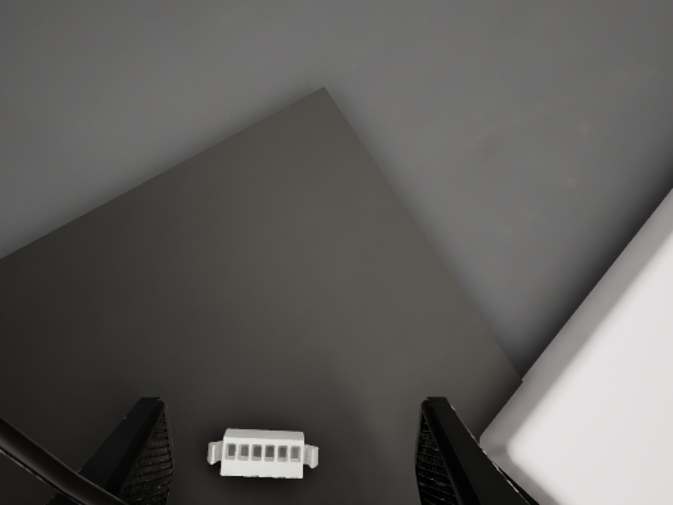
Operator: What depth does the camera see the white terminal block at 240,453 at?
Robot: 15.9 centimetres
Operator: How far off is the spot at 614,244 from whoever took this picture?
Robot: 20.2 centimetres
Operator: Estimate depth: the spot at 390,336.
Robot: 17.9 centimetres
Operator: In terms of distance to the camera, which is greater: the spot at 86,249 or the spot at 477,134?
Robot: the spot at 477,134
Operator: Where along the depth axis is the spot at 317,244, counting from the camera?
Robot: 18.3 centimetres
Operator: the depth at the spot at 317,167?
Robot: 19.0 centimetres
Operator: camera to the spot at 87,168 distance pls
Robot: 18.8 centimetres
